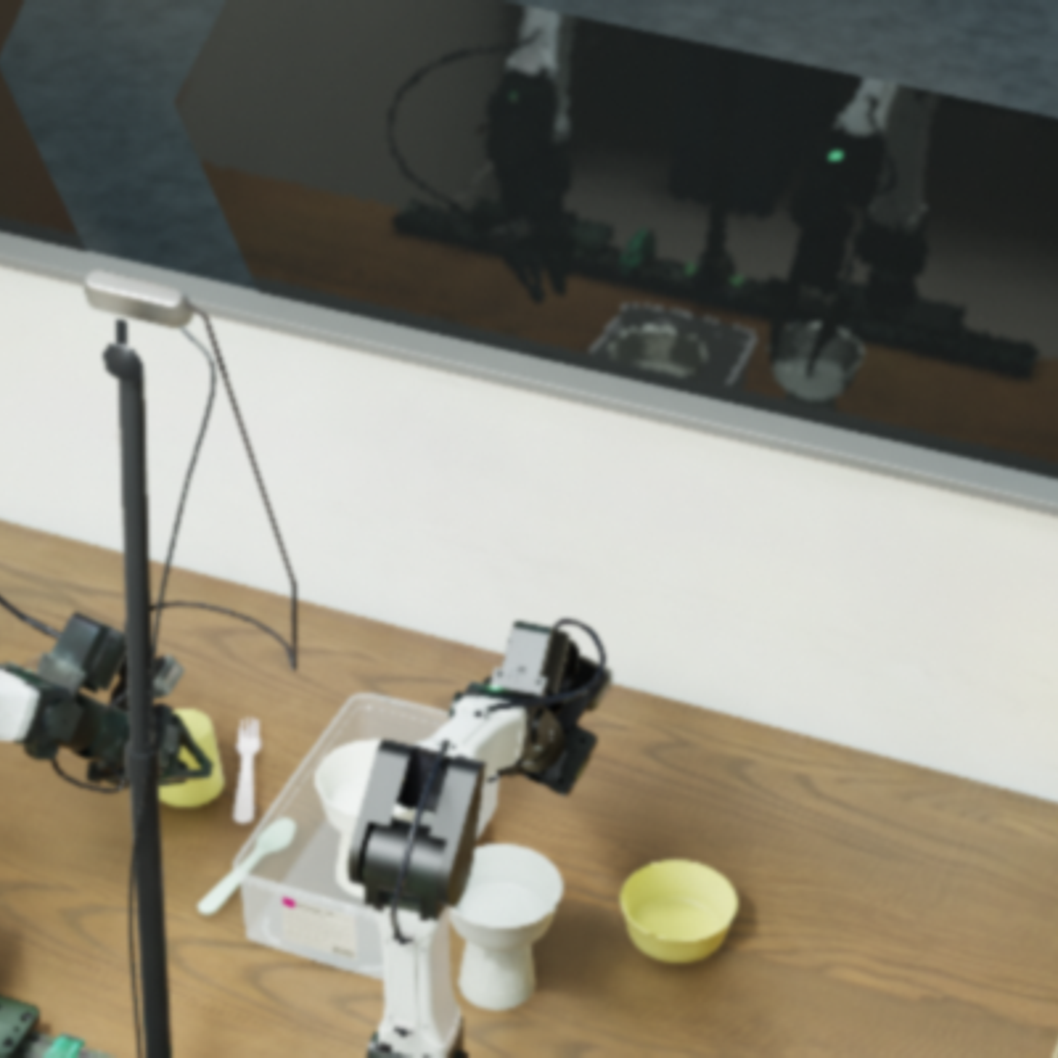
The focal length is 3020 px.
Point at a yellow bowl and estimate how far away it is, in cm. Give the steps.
Location: (681, 913)
Opposite edges: (624, 911), (735, 911)
Apparent span = 735 - 624 = 111 px
Actual span ≈ 11.4 cm
Depth = focal length · actual span / apparent span = 3020 · 11.4 / 111 = 310.2 cm
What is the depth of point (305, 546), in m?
3.473
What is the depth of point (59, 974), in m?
3.012
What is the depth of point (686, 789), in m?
3.288
